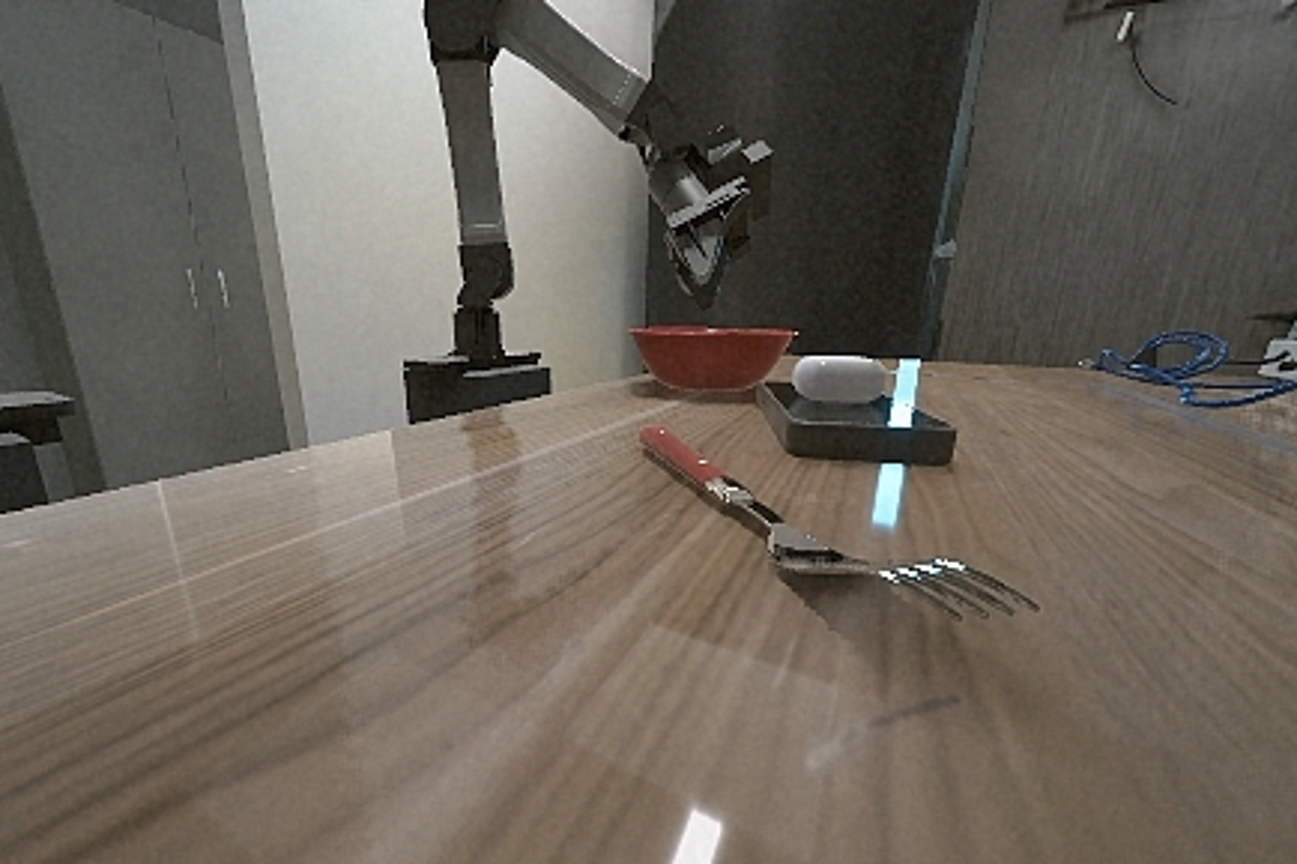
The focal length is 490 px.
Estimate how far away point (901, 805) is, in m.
0.073
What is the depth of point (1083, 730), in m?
0.086
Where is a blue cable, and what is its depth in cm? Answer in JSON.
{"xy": [1184, 372], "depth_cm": 52.1}
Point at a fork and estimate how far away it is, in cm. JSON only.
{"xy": [802, 560], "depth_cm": 14.0}
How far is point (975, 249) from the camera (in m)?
1.666
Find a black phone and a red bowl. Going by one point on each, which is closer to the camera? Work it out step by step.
Black phone: pixel (907, 426), depth ≈ 23.6 cm
Red bowl: pixel (670, 348), depth ≈ 42.6 cm
Compare the depths: 23.6 < 42.6
Closer to the camera: black phone
